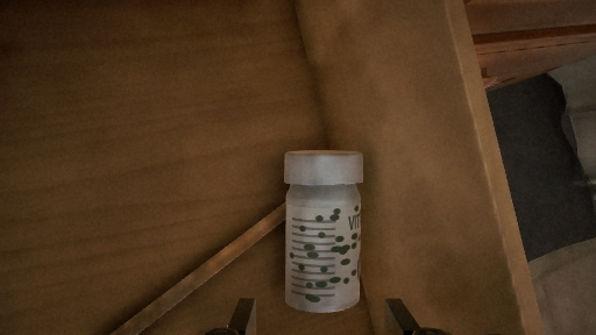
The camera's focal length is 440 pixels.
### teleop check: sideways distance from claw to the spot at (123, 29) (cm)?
9.7 to the left

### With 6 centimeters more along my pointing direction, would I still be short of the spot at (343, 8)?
no

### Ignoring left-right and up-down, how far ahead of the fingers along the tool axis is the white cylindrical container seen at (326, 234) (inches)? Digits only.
0.7

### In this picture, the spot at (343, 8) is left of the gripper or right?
right

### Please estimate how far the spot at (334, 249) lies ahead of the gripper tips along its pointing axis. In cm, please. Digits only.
1.7

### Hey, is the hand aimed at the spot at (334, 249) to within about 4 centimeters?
yes

